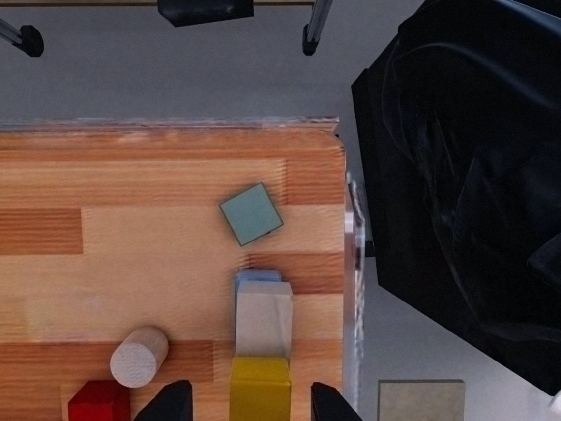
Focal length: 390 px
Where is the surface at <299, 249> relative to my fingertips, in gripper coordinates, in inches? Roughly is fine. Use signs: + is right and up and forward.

[+1, +2, +4]

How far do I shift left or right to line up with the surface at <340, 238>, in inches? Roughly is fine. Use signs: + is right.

+2

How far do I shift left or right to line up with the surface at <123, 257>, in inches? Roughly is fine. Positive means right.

-3

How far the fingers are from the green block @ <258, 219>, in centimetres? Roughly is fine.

10

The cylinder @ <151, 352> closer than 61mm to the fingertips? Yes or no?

no

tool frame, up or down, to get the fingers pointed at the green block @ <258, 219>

up

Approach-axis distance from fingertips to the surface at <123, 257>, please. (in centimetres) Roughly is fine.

9

